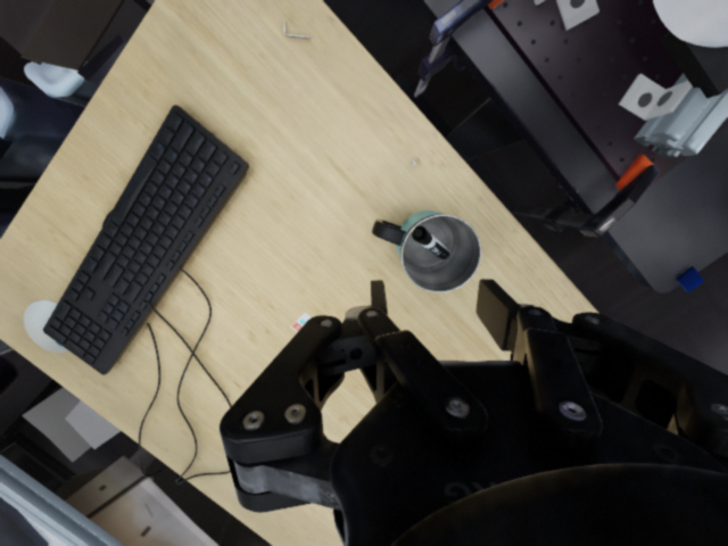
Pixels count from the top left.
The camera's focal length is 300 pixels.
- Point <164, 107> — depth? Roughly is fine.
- 0.42 metres.
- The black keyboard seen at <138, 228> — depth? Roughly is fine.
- 0.44 metres.
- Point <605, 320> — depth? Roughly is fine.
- 0.11 metres.
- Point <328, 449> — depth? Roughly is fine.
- 0.07 metres.
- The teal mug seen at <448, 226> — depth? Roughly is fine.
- 0.43 metres.
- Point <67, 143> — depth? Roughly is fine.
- 0.44 metres.
